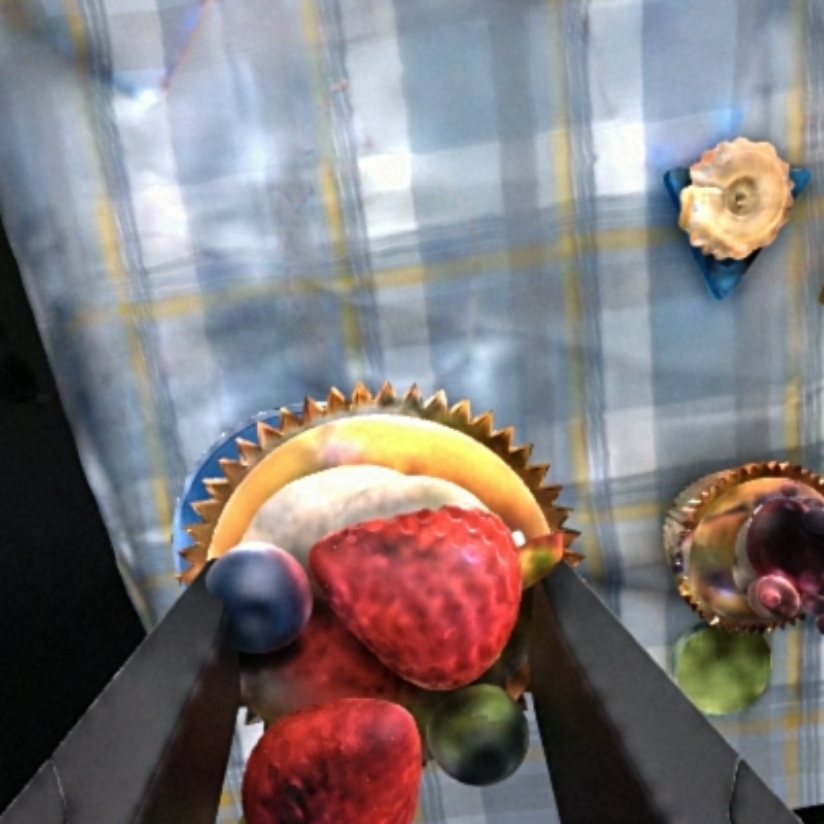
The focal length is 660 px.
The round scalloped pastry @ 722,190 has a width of 4.1 centimetres.
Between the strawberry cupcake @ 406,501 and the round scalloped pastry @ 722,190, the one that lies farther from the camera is the round scalloped pastry.
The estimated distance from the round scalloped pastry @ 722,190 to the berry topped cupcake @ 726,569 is 14.0 centimetres.
